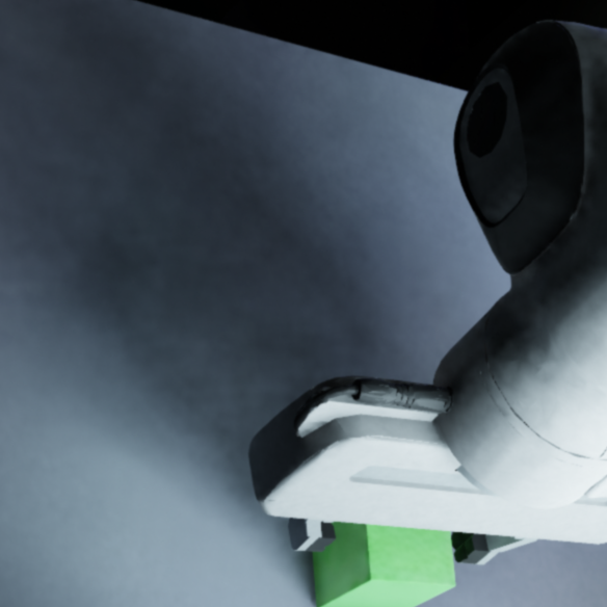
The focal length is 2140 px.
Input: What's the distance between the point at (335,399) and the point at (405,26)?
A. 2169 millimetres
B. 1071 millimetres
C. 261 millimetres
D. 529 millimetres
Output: B.
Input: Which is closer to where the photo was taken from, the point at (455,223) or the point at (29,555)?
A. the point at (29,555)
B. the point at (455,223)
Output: A.
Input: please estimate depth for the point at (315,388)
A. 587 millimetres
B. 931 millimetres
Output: B.
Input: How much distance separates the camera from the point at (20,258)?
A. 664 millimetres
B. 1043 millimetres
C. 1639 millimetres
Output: B.
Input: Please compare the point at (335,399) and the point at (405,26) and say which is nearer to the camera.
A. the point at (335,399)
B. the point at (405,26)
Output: A.
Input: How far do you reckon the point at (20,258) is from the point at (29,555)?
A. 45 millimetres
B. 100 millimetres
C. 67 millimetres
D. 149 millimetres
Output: D.
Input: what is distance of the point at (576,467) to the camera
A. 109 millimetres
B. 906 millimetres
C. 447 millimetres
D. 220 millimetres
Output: B.
